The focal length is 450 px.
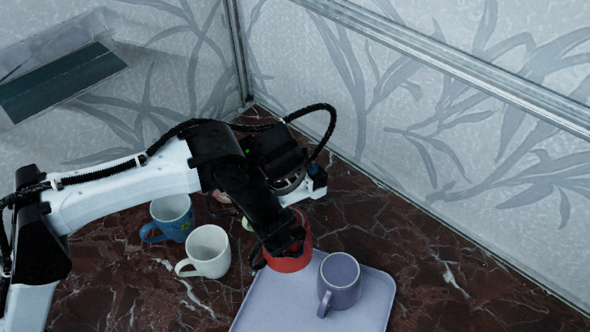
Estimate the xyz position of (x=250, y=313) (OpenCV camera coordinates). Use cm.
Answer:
(-8.6, 28.4, 87.1)

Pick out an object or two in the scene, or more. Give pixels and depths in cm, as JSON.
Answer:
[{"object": "purple grey mug", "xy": [342, 273], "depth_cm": 82.6}, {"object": "clear bin", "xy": [24, 58], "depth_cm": 80.9}, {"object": "white mug", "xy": [211, 242], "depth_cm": 92.7}]

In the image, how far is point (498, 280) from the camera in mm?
896

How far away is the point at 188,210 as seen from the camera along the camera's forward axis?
0.911 m

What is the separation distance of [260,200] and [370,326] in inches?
14.30

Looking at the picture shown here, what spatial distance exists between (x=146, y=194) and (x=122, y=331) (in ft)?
1.418

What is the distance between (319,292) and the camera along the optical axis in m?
0.857

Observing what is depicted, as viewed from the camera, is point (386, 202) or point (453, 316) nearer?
point (453, 316)

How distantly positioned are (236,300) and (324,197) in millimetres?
304

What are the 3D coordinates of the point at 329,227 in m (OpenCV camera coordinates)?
(0.076, 0.135, 0.991)

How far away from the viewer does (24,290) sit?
1.927ft

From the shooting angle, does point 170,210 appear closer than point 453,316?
No

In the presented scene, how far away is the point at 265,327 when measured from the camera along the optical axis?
0.853m

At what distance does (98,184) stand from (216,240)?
0.417 meters

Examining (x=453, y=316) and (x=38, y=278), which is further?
(x=453, y=316)

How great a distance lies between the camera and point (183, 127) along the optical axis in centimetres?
59.0

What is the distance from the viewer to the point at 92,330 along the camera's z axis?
34.04 inches

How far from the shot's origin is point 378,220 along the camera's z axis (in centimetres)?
99.8
